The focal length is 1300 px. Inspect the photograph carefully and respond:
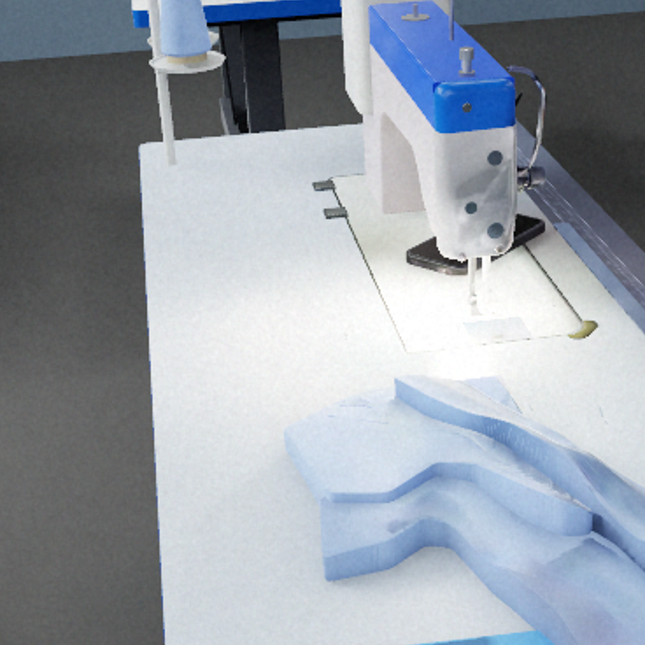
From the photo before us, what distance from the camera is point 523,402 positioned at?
108.2 centimetres

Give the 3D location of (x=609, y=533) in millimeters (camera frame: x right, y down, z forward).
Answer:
(194, 143, 871)

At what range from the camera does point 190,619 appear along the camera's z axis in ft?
2.804

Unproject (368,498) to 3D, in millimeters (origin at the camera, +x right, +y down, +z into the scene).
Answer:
(33, 124, 918)

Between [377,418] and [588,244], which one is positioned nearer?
[377,418]

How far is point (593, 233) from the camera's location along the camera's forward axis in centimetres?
140.3

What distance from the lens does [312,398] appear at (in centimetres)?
111.0

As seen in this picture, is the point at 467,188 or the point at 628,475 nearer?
the point at 628,475

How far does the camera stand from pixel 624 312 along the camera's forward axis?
122.3cm

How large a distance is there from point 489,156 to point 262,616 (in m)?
0.483

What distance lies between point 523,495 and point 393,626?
0.423 feet

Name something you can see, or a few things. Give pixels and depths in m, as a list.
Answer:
- white blue sewing machine [426,97]: 1.159 m
- blue thread cone [190,28]: 1.543 m

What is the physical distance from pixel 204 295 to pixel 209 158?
17.06 inches

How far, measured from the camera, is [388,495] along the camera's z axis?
0.916 meters

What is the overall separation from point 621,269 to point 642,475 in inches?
15.37

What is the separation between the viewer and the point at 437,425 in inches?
39.60

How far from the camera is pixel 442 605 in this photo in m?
0.849
